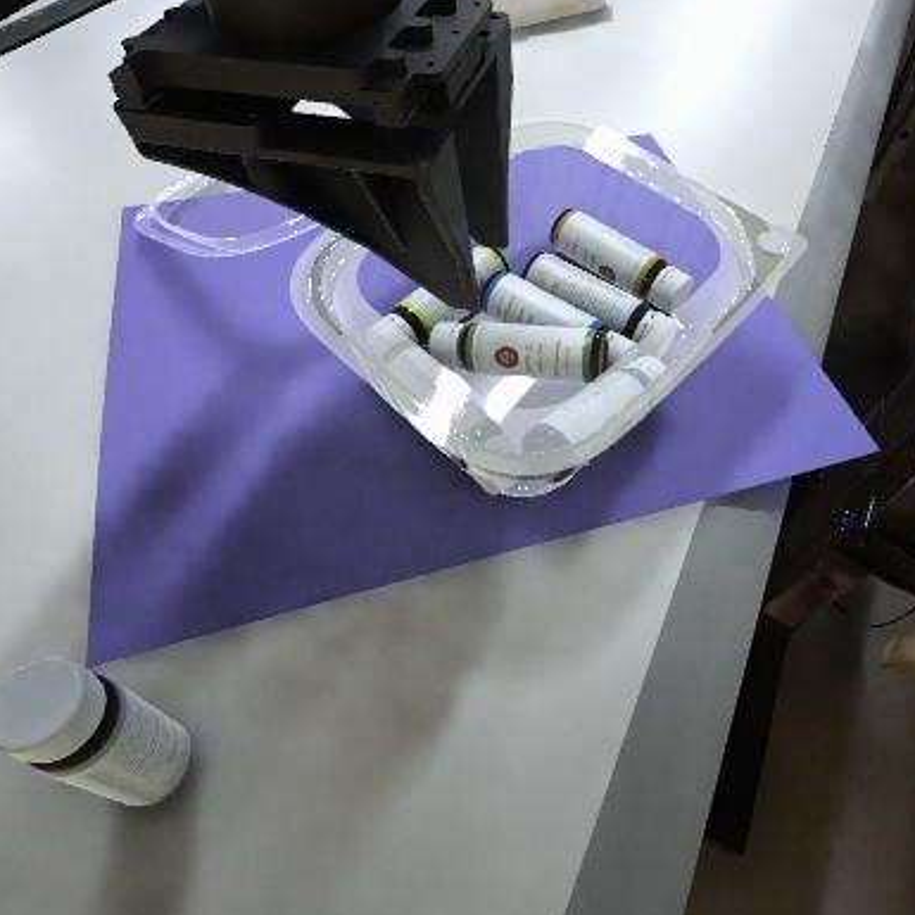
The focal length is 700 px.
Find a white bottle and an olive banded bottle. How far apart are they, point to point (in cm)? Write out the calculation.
White bottle: at (633, 276), depth ~ 34.9 cm
Olive banded bottle: at (559, 360), depth ~ 29.4 cm
Offset in the image plane ~ 5.7 cm
Depth offset = 34.9 - 29.4 = 5.5 cm
Total distance = sqrt(offset in the image plane**2 + depth offset**2) = sqrt(5.7**2 + 5.5**2) = 7.9 cm
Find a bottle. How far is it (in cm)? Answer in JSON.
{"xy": [162, 752], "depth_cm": 20.3}
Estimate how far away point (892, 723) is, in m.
0.904
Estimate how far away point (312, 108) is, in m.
0.475
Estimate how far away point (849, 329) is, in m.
1.354
